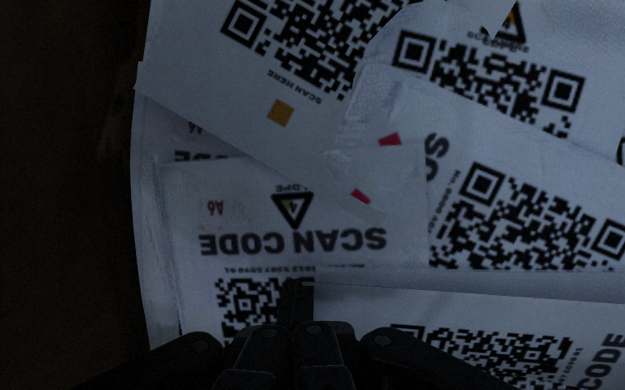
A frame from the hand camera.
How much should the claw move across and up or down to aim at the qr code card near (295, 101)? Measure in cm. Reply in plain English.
0.2 cm to the left and 7.5 cm up to line up with the qr code card near (295, 101).
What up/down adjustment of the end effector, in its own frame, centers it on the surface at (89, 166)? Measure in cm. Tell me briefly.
It's 5.1 cm up in the gripper's frame.
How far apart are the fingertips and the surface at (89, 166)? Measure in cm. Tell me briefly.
About 9.6 cm from the surface at (89, 166).
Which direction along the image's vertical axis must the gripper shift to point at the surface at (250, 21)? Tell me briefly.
That's a move up.
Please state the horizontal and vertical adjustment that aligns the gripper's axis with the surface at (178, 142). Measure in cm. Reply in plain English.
5.2 cm to the left and 5.9 cm up to line up with the surface at (178, 142).
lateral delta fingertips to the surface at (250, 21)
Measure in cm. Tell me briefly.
Around 1.8 cm to the left.
